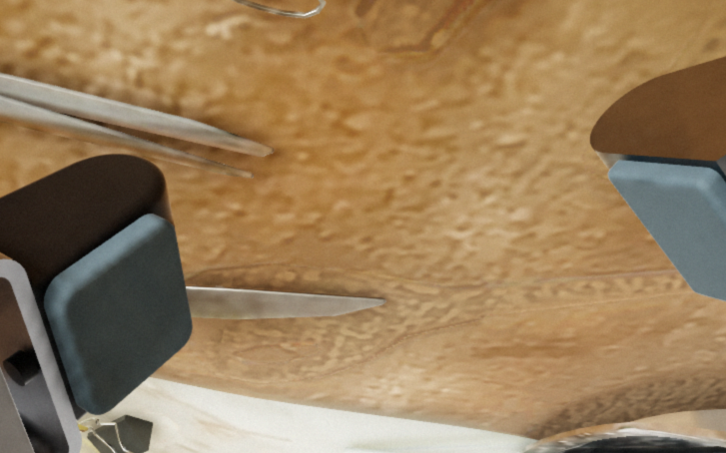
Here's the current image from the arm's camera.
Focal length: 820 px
### Depth reading at the binder clip near (132,437)?
31.9cm

### How much extra depth does the knife near (227,301) have over pixel (94,105)?
5.9cm

### Tell me how far into the scene pixel (645,78) sits, measured from the camera.
17.2cm

### Camera distance of the scissors near (12,98)?
17.1cm

### What's the depth to pixel (154,73)?
17.2cm

### Which of pixel (296,27) and pixel (156,294) is at the greater distance from the camera?
Pixel (296,27)

### Camera distance of pixel (322,329)?
25.2cm

